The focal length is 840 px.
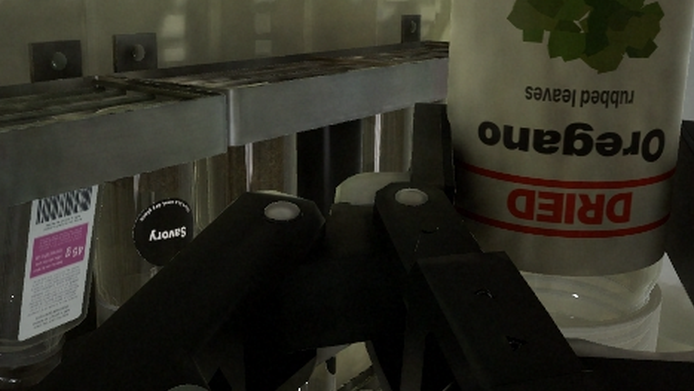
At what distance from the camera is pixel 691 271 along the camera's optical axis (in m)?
0.143

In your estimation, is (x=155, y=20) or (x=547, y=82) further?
(x=155, y=20)

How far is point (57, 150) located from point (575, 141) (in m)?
0.209

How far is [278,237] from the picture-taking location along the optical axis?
113 millimetres

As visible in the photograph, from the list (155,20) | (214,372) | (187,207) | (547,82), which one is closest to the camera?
(214,372)

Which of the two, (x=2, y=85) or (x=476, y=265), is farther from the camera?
(x=2, y=85)

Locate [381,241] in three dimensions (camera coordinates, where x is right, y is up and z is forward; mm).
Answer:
(5, -7, 119)

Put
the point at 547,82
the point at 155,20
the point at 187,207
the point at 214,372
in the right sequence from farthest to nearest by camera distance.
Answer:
1. the point at 155,20
2. the point at 187,207
3. the point at 547,82
4. the point at 214,372

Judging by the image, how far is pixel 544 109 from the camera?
13.4 centimetres

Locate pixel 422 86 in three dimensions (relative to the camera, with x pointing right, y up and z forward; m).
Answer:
(0.045, 0.064, 0.491)

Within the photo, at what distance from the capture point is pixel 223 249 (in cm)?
10.9

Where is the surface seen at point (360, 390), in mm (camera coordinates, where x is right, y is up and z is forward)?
(11, -152, 656)

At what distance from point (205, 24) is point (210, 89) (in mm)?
105

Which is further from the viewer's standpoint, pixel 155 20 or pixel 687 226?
pixel 155 20

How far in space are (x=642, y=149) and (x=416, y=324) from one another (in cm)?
5.7

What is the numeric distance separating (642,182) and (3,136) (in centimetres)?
21.0

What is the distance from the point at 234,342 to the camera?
10.3cm

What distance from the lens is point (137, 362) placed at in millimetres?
89

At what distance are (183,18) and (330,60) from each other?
0.106m

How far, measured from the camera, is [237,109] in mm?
364

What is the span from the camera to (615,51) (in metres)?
0.130

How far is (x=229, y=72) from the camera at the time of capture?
467 millimetres
